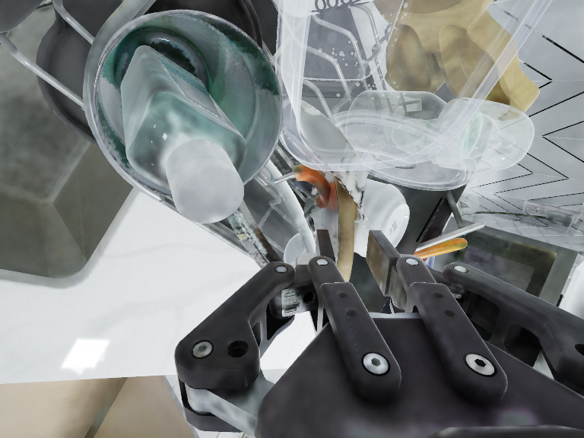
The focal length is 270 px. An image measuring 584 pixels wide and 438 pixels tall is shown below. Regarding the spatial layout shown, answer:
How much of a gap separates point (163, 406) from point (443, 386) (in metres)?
1.263

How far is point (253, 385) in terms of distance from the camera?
7.6 centimetres

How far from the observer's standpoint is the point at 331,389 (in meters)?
0.068

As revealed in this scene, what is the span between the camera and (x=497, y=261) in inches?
30.64

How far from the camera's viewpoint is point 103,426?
1.163 meters

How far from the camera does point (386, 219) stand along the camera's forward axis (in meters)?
0.257

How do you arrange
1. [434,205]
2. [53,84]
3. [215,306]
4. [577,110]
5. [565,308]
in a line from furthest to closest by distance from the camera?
1. [565,308]
2. [577,110]
3. [215,306]
4. [434,205]
5. [53,84]

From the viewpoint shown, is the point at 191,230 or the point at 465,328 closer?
the point at 465,328

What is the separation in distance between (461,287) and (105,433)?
1.589 m

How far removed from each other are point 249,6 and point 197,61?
0.053 metres

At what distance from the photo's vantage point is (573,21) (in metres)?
0.358

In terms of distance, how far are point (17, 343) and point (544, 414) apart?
1.036 feet

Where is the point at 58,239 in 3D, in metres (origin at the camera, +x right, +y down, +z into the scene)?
(-0.256, 0.022, 0.300)

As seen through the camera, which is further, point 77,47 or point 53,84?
point 77,47

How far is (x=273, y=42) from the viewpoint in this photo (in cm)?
28.1

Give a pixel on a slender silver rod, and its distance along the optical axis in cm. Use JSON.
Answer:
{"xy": [427, 243], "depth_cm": 33.0}

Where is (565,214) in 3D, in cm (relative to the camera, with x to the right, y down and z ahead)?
(72.9, -1.1, 73.0)

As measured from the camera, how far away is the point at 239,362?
73 mm
